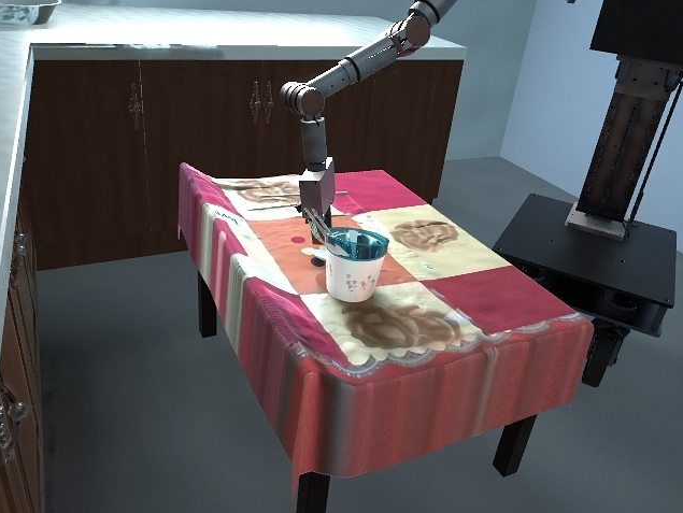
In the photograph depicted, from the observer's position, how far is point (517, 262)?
176.0 cm

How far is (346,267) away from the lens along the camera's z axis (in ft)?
3.685

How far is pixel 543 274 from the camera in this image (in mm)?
1692

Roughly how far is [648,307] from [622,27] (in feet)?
2.440

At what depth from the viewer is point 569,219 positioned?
1818mm

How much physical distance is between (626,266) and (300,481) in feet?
3.525

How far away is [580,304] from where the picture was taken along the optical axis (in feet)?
5.195

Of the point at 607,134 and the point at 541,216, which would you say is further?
the point at 541,216

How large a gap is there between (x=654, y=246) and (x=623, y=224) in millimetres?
111

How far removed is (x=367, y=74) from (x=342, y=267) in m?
0.417

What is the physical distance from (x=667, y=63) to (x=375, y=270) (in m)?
0.859

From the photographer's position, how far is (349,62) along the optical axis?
1.201 meters

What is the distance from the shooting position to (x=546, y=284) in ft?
5.456

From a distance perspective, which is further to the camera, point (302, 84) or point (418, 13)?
point (418, 13)

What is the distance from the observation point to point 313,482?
1087 mm

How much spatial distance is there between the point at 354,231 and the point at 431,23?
557mm

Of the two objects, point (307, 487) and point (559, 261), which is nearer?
point (307, 487)

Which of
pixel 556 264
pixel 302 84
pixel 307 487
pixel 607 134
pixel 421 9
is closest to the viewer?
pixel 307 487

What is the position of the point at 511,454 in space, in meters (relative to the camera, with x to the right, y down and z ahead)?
(0.404, 0.470, 1.384)

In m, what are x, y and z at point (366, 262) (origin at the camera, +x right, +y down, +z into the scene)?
(0.047, 0.012, 1.116)

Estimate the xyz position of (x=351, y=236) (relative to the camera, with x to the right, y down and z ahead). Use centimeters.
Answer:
(1.9, -3.9, 111.9)

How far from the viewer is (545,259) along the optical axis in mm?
1599

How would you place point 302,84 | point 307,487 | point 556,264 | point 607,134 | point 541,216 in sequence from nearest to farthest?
point 307,487
point 302,84
point 556,264
point 607,134
point 541,216
